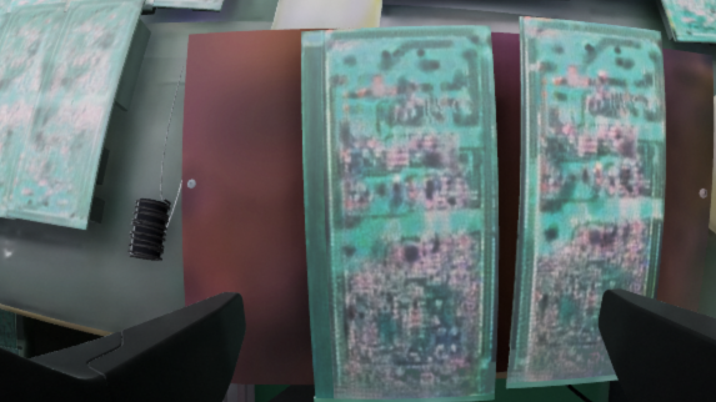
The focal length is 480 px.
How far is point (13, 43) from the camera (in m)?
0.240
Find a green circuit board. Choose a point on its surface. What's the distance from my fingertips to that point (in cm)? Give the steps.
Where the fingertips would meet: pixel (426, 319), depth ≈ 10.6 cm
Green circuit board: pixel (367, 260), depth ≈ 16.9 cm
Ahead = object depth - fingertip depth = 16.9 - 10.6 = 6.3 cm
Right of the fingertips ≈ -1.5 cm
Down from the fingertips ≈ -0.2 cm
Distance = √(ahead² + right² + down²) = √(6.3² + (-1.5)² + (-0.2)²) = 6.5 cm
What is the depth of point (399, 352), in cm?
16.9
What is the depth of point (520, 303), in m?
0.167
